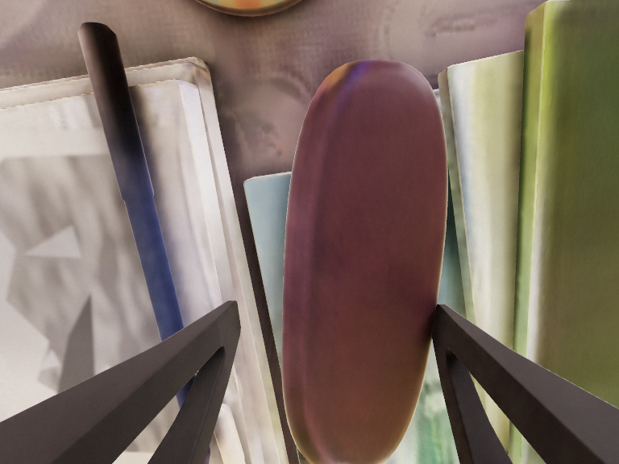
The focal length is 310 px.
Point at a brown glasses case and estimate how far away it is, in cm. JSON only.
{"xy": [376, 133], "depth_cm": 8.7}
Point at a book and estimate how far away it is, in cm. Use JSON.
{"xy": [486, 242], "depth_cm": 11.7}
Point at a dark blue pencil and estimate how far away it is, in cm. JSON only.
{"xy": [115, 87], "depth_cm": 8.9}
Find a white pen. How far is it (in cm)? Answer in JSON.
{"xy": [222, 433], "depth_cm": 12.2}
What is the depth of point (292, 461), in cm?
17.9
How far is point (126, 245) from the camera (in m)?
0.109
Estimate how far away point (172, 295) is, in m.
0.108
